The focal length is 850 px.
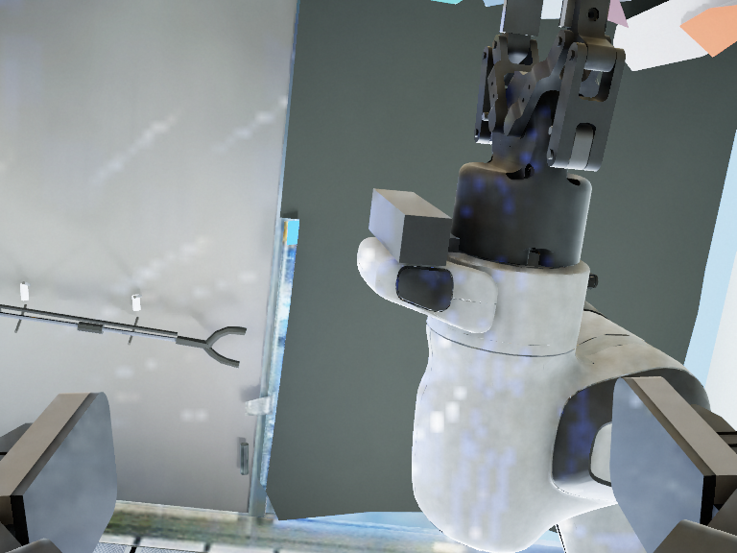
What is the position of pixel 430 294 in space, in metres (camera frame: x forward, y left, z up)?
(0.456, -0.033, -0.009)

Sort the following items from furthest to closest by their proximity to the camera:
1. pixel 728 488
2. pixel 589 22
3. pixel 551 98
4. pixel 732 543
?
1. pixel 551 98
2. pixel 589 22
3. pixel 728 488
4. pixel 732 543

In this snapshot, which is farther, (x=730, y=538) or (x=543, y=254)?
(x=543, y=254)

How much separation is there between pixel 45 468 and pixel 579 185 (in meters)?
0.384

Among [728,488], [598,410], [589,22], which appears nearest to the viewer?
[728,488]

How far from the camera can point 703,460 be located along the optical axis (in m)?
0.111

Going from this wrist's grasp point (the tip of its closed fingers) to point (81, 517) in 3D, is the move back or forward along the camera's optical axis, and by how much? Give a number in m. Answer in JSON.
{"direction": "back", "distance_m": 0.023}

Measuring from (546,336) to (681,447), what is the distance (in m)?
0.352

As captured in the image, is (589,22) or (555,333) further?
(555,333)

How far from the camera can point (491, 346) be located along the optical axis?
462mm

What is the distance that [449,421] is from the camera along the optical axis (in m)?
0.480

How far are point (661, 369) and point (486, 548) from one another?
0.146 meters

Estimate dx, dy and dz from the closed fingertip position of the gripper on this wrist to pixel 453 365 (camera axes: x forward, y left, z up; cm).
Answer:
(32.8, -4.9, -2.4)

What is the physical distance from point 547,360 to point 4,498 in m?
0.389

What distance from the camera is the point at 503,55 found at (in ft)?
1.645

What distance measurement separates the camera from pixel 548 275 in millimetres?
453

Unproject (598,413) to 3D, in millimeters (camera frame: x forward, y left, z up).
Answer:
(474, -128, -76)

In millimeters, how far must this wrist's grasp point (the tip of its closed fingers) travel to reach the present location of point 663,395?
51

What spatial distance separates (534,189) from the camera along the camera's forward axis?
447 mm

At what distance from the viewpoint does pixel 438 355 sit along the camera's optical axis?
0.488m

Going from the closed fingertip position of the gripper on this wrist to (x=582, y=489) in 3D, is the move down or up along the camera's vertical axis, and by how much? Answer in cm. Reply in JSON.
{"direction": "down", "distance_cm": 9.6}

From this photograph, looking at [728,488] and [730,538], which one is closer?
[730,538]

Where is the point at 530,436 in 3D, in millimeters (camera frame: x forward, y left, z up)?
(475, -90, -89)

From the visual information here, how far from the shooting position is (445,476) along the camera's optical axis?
0.487 m

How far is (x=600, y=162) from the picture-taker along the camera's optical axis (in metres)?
0.416

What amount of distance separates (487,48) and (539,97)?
0.102 meters

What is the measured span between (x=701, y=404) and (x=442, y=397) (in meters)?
0.154
